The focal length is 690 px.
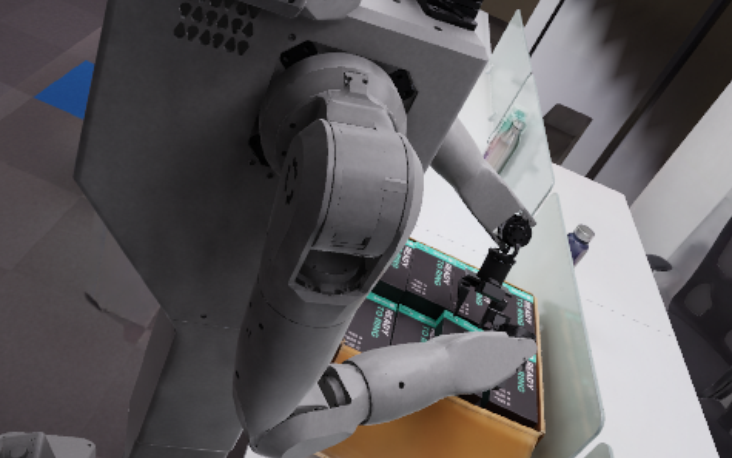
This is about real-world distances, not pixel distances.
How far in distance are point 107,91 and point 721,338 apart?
9.004 feet

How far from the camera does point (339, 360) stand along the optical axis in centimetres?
133.1

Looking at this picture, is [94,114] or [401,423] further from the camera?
[401,423]

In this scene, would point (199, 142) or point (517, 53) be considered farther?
point (517, 53)

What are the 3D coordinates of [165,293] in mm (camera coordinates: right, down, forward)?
(-255, 83, 864)

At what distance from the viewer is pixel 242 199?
0.790 meters

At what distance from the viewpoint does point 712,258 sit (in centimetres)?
279.5

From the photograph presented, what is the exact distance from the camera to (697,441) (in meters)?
1.908

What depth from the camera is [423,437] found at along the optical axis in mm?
1341

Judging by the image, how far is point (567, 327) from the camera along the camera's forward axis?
159.0cm

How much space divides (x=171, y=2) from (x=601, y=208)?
246.1 centimetres

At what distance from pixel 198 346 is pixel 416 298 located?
0.699 meters

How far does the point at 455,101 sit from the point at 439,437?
2.629ft

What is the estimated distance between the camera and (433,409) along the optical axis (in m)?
1.346

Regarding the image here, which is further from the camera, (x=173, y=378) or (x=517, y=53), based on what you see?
(x=517, y=53)

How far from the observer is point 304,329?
700 mm

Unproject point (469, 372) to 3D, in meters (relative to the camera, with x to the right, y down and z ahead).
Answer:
(0.157, 0.219, 1.071)

